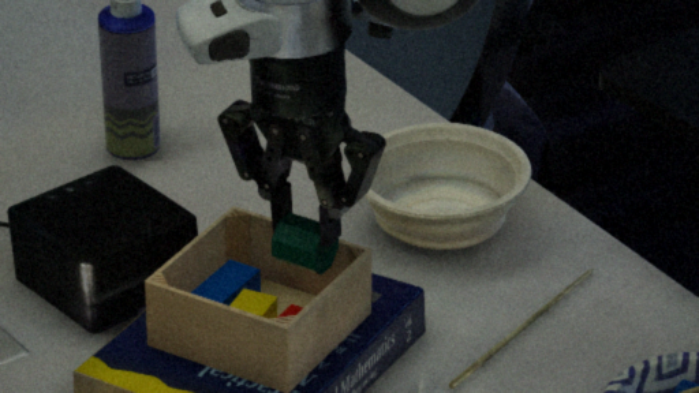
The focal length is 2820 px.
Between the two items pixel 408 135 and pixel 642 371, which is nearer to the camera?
pixel 642 371

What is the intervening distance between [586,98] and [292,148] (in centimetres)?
203.8

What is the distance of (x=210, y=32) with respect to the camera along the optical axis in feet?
6.850

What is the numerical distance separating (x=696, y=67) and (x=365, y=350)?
410mm

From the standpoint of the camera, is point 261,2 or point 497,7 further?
point 497,7

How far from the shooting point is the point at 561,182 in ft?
13.040

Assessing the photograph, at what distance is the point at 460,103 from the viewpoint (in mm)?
2850

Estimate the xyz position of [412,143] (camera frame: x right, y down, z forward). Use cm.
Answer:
(5.6, -4.6, 249.4)

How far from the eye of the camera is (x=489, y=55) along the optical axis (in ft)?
9.228

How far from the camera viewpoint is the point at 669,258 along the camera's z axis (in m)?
3.804

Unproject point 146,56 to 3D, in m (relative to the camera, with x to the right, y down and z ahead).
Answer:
(-0.181, -0.125, 2.515)

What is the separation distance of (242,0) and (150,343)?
0.303 meters

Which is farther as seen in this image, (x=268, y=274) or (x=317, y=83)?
(x=268, y=274)

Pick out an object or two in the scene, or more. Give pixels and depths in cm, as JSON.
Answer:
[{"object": "white bowl", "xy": [471, 183], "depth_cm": 249.9}, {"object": "spray bottle", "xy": [129, 96], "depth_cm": 252.7}, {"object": "green block", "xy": [291, 235], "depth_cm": 222.0}, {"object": "blue textbook", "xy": [400, 318], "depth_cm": 227.9}]

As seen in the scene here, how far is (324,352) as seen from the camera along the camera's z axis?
221.6 centimetres

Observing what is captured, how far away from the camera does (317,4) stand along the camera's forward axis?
208.1cm

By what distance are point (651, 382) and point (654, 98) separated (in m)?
0.271

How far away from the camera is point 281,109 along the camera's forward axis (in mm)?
2132
